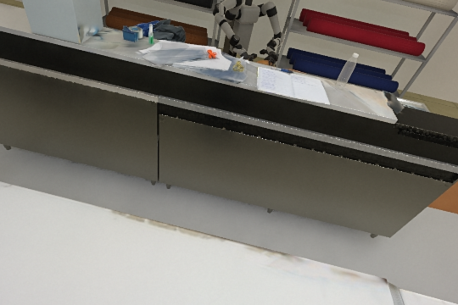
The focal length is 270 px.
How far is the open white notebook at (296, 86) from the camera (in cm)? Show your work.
Physical span ≈ 41.9 cm
Edges: (257, 78), (325, 92)
Apparent span = √((325 − 257)² + (92 − 78)²) = 69 px
Distance = focal length × physical span ÷ apparent span = 270 × 41.9 ÷ 69 = 164.0 cm
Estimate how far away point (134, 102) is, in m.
1.775
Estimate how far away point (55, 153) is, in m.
2.276
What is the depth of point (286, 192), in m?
2.107
